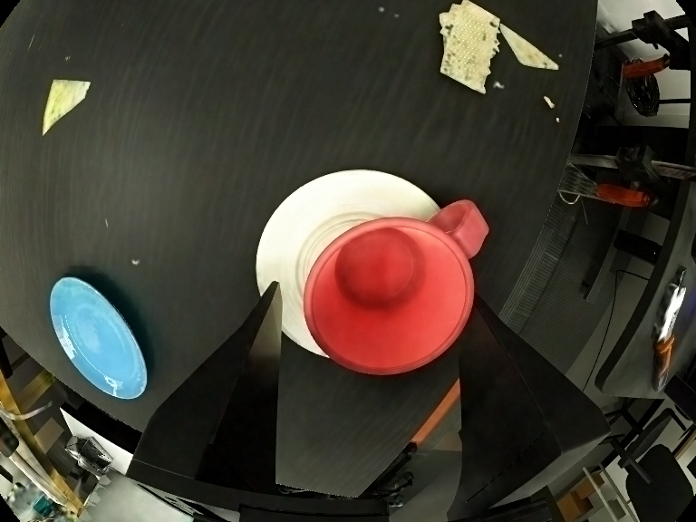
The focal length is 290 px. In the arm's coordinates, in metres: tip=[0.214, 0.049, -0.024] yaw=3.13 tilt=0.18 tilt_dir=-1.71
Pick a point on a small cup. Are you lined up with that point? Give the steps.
Small cup: at (420, 276)
Where the gripper would land: (367, 277)
Gap right in the picture ~ 0.025 m
Gap up in the picture ~ 0.001 m
Picture right, in the arm's axes = (cos(yaw), sin(yaw)) = (cos(3.13), sin(3.13)) = (-1.000, 0.012)
Picture up, in the arm's axes = (-sin(yaw), cos(yaw)) = (-0.012, -1.000)
Move = gap right * picture right + gap up * picture up = 0.025 * (-1.000, 0.012) + 0.001 * (-0.012, -1.000) = (-0.025, -0.001) m
Goal = tip + move = (0.214, 0.049) + (-0.025, -0.001) = (0.189, 0.048) m
Length of the move = sqrt((-0.025)**2 + (-0.001)**2) = 0.025 m
Lined up (within 0.02 m)? 0.025 >= 0.02, so no
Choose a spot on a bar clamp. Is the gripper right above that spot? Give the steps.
Bar clamp: at (657, 179)
Where the gripper would land: (367, 277)
Gap right in the picture ~ 0.277 m
Gap up in the picture ~ 0.074 m
Picture right, in the arm's axes = (cos(yaw), sin(yaw)) = (cos(3.13), sin(3.13)) = (-1.000, 0.012)
Picture up, in the arm's axes = (-sin(yaw), cos(yaw)) = (-0.012, -1.000)
Move = gap right * picture right + gap up * picture up = 0.277 * (-1.000, 0.012) + 0.074 * (-0.012, -1.000) = (-0.278, -0.071) m
Goal = tip + move = (0.214, 0.049) + (-0.278, -0.071) = (-0.064, -0.022) m
Length of the move = sqrt((-0.278)**2 + (-0.071)**2) = 0.287 m
Lined up (within 0.02 m)? 0.287 >= 0.02, so no
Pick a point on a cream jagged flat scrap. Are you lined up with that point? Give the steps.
Cream jagged flat scrap: at (465, 64)
Where the gripper would land: (367, 277)
Gap right in the picture ~ 0.046 m
Gap up in the picture ~ 0.102 m
Picture right, in the arm's axes = (cos(yaw), sin(yaw)) = (cos(3.13), sin(3.13)) = (-1.000, 0.012)
Picture up, in the arm's axes = (-sin(yaw), cos(yaw)) = (-0.012, -1.000)
Move = gap right * picture right + gap up * picture up = 0.046 * (-1.000, 0.012) + 0.102 * (-0.012, -1.000) = (-0.047, -0.101) m
Goal = tip + move = (0.214, 0.049) + (-0.047, -0.101) = (0.167, -0.052) m
Length of the move = sqrt((-0.047)**2 + (-0.101)**2) = 0.111 m
Lined up (within 0.02 m)? 0.111 >= 0.02, so no
